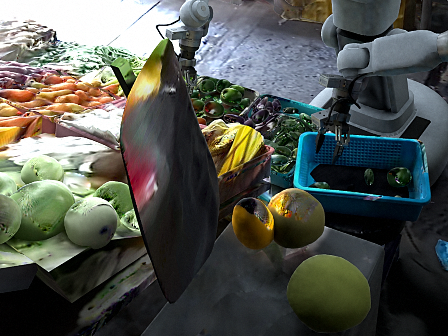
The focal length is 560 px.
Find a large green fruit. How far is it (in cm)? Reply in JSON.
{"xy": [343, 303], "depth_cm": 108.3}
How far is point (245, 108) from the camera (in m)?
2.030
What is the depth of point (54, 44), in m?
2.721
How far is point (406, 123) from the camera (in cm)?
213.8
